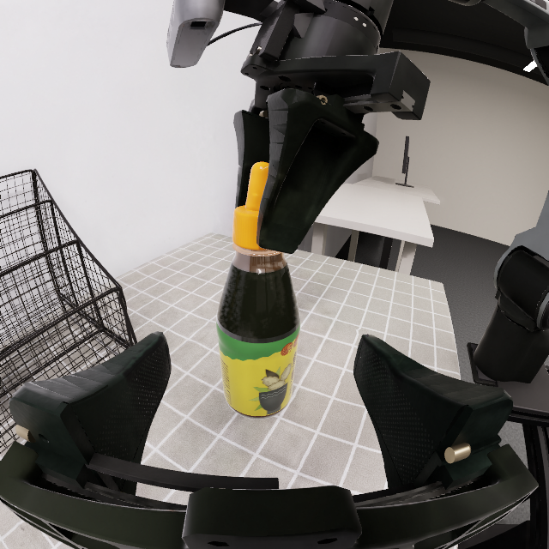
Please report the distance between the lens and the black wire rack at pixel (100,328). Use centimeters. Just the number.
26.8
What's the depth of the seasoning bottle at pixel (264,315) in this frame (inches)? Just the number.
5.9
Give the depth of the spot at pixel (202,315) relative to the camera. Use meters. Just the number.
0.390
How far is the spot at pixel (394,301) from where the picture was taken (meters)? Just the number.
0.442
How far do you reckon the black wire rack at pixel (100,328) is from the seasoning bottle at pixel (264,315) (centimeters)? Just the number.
23.4
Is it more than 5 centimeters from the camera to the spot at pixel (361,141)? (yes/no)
yes
